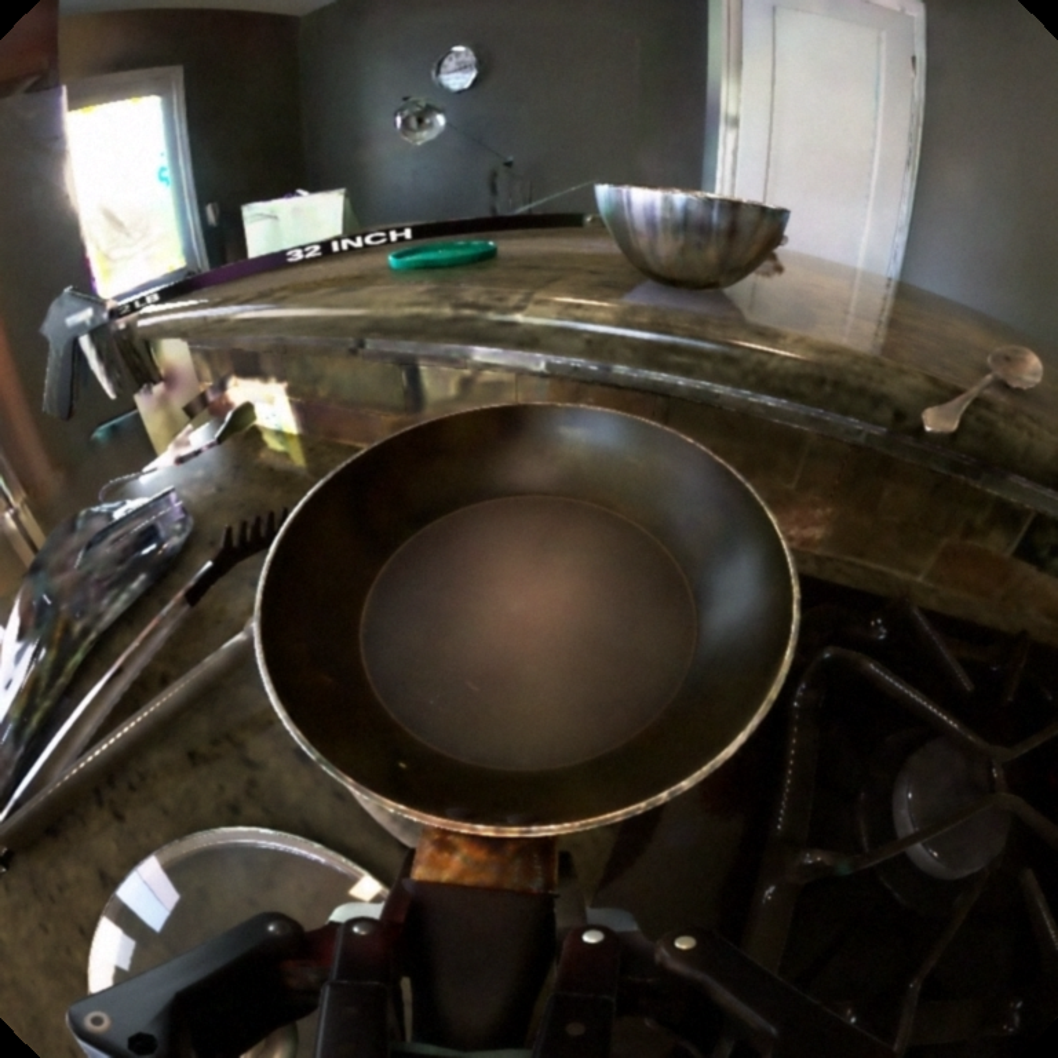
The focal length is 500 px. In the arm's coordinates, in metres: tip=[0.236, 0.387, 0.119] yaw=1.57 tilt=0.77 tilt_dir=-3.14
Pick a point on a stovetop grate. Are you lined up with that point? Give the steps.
Stovetop grate: pixel (886, 631)
Where the gripper would land if lowered vertically: (504, 902)
Error right in the picture ≈ 0.218 m
Error up in the picture ≈ 0.111 m
Picture right, in the arm's axes = (cos(yaw), sin(yaw)) = (cos(1.57), sin(1.57)) = (0.001, 1.000)
Picture up, in the arm's axes = (-sin(yaw), cos(yaw)) = (-1.000, 0.001)
Move = error right × picture right + error up × picture up = 0.218 × (0.001, 1.000) + 0.111 × (-1.000, 0.001) = (-0.111, 0.218) m
New position = tip + move = (0.236, 0.387) + (-0.111, 0.218) = (0.125, 0.605) m
Distance to move = √((-0.111)² + 0.218²) = 0.245 m
Lined up (within 0.02 m)? 0.245 ≥ 0.02, so no
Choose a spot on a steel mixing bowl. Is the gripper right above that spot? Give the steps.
Steel mixing bowl: pixel (712, 225)
Where the gripper would land if lowered vertically: (504, 902)
Error right in the picture ≈ 0.107 m
Error up in the picture ≈ 0.236 m
Picture right, in the arm's axes = (cos(yaw), sin(yaw)) = (cos(1.57), sin(1.57)) = (0.001, 1.000)
Picture up, in the arm's axes = (-sin(yaw), cos(yaw)) = (-1.000, 0.001)
Move = error right × picture right + error up × picture up = 0.107 × (0.001, 1.000) + 0.236 × (-1.000, 0.001) = (-0.236, 0.107) m
New position = tip + move = (0.236, 0.387) + (-0.236, 0.107) = (0.000, 0.494) m
Distance to move = √((-0.236)² + 0.107²) = 0.259 m
Lined up (within 0.02 m)? 0.259 ≥ 0.02, so no
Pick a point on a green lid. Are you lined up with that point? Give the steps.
Green lid: pixel (453, 254)
Where the gripper would land if lowered vertically: (504, 902)
Error right in the picture ≈ -0.051 m
Error up in the picture ≈ 0.404 m
Picture right, in the arm's axes = (cos(yaw), sin(yaw)) = (cos(1.57), sin(1.57)) = (0.001, 1.000)
Picture up, in the arm's axes = (-sin(yaw), cos(yaw)) = (-1.000, 0.001)
Move = error right × picture right + error up × picture up = -0.051 × (0.001, 1.000) + 0.404 × (-1.000, 0.001) = (-0.404, -0.051) m
New position = tip + move = (0.236, 0.387) + (-0.404, -0.051) = (-0.168, 0.336) m
Distance to move = √((-0.404)² + (-0.051)²) = 0.407 m
Lined up (within 0.02 m)? 0.407 ≥ 0.02, so no
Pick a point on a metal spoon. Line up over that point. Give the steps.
Metal spoon: pixel (1017, 367)
Where the gripper would land if lowered vertically: (504, 902)
Error right in the picture ≈ 0.325 m
Error up in the picture ≈ 0.190 m
Picture right, in the arm's axes = (cos(yaw), sin(yaw)) = (cos(1.57), sin(1.57)) = (0.001, 1.000)
Picture up, in the arm's axes = (-sin(yaw), cos(yaw)) = (-1.000, 0.001)
Move = error right × picture right + error up × picture up = 0.325 × (0.001, 1.000) + 0.190 × (-1.000, 0.001) = (-0.190, 0.325) m
New position = tip + move = (0.236, 0.387) + (-0.190, 0.325) = (0.046, 0.712) m
Distance to move = √((-0.190)² + 0.325²) = 0.376 m
Lined up to begin with (within 0.02 m)? 0.376 ≥ 0.02, so no
